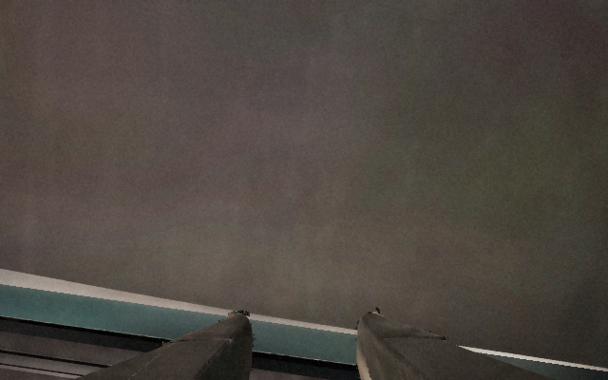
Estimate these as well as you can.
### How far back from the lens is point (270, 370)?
Close to 203 mm.

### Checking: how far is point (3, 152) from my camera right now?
About 202 mm from the camera.

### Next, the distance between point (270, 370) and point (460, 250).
Approximately 75 mm.

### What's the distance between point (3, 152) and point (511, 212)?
Roughly 166 mm.

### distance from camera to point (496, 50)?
I'd say 191 mm.

